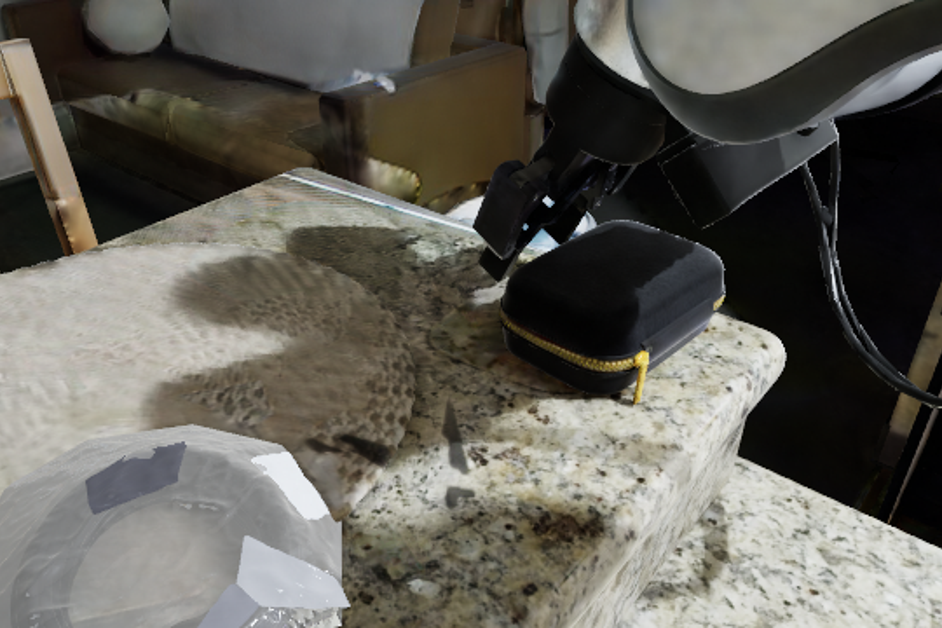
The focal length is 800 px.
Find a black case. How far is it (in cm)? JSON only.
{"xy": [585, 328], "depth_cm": 45.6}
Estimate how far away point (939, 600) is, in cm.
49.5
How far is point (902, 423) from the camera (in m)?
1.736
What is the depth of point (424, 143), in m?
2.504
